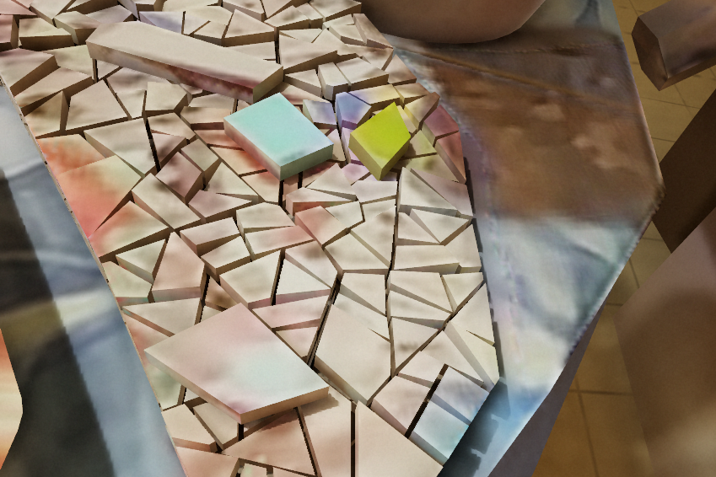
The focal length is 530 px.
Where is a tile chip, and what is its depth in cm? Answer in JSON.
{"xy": [201, 357], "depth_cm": 7.3}
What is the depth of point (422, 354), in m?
0.083
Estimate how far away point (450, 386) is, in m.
0.081
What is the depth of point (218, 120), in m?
0.106
